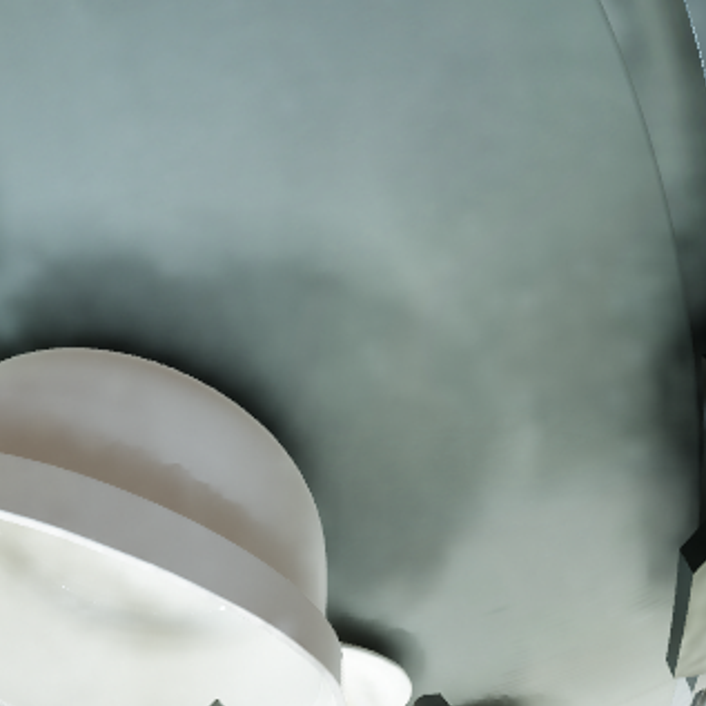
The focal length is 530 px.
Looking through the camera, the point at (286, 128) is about 0.09 m away.
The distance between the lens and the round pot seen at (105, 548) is 0.06 m.
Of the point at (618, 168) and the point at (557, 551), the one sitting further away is the point at (557, 551).
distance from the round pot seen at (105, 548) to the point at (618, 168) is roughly 0.11 m
